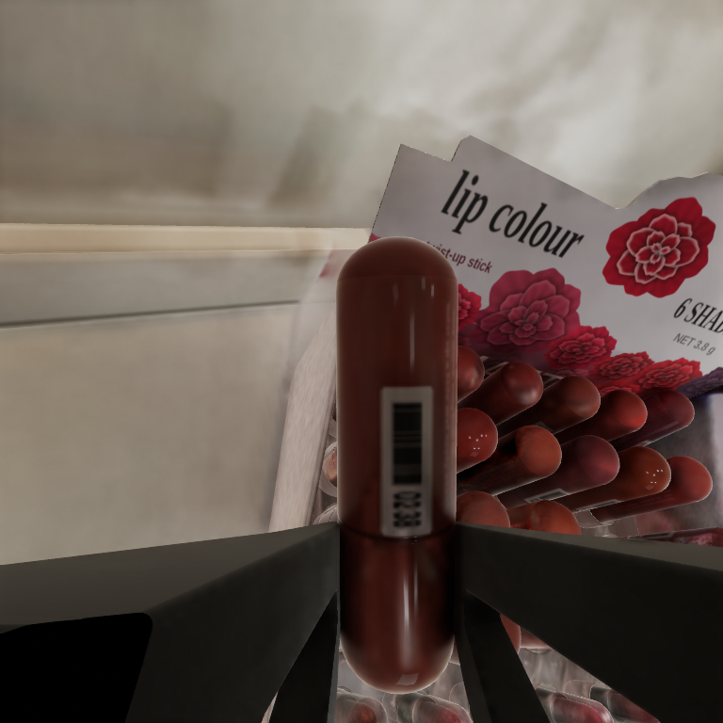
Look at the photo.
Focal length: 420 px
Q1. How far does the reddish brown lipstick tube seen at x=397, y=421 lie from the point of view of this shot? Answer in m. Answer in a sentence.
A1. It's roughly 0.066 m from the lens.

Q2. does the camera sit more than 0.3 m from pixel x=618, y=413
Yes or no?
A2. No.

Q3. Estimate the distance between the camera and pixel x=693, y=472. Answer in m. Tell me briefly.
A3. Roughly 0.193 m.

Q4. What distance is pixel x=467, y=449 from the camera at? Answer in m. Answer in a sentence.
A4. Pixel x=467, y=449 sits about 0.156 m away.

Q5. What's the depth of pixel x=573, y=189 in this frame? Answer in m. Tell me briefly.
A5. 0.153 m or so.

Q6. How far away from the viewer does pixel x=368, y=264 sit? Answer in m. Answer in a sentence.
A6. The camera is 0.067 m from pixel x=368, y=264.

